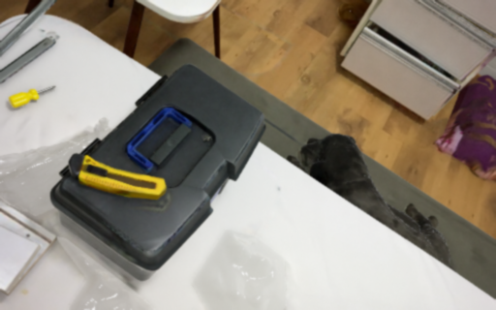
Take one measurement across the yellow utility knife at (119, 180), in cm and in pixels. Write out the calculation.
Actual span ≈ 14.3 cm
Edges: (68, 165), (163, 194)
Span in the image = sqrt((163 - 68)^2 + (194 - 165)^2) = 99 px
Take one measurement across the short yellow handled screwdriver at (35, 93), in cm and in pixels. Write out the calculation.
Actual span ≈ 8.7 cm
Edges: (9, 102), (55, 87)
Span in the image = sqrt((55 - 9)^2 + (102 - 87)^2) = 48 px
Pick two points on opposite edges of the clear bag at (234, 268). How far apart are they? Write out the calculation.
Actual span ≈ 15.7 cm
Edges: (198, 268), (284, 268)
Span in the image = 284 - 198 = 86 px
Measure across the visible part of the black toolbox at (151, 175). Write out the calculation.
Actual span ≈ 35.9 cm
Edges: (87, 243), (232, 91)
Span in the image = sqrt((232 - 87)^2 + (243 - 91)^2) = 210 px
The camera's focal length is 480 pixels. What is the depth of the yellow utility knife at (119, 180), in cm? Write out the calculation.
Depth = focal length * actual span / span in the image = 480 * 14.3 / 99 = 69.3 cm
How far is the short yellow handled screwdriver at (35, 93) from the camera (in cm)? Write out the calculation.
Depth = focal length * actual span / span in the image = 480 * 8.7 / 48 = 87.0 cm
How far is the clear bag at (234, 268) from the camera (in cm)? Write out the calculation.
Depth = focal length * actual span / span in the image = 480 * 15.7 / 86 = 87.6 cm
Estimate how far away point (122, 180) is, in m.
0.718
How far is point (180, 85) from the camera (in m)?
0.860
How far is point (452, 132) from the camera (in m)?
2.054
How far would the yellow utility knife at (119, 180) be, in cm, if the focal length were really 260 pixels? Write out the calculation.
Depth = focal length * actual span / span in the image = 260 * 14.3 / 99 = 37.6 cm
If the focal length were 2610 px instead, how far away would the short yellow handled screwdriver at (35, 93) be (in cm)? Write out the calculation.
Depth = focal length * actual span / span in the image = 2610 * 8.7 / 48 = 473.1 cm
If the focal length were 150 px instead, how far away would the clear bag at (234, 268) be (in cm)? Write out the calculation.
Depth = focal length * actual span / span in the image = 150 * 15.7 / 86 = 27.4 cm
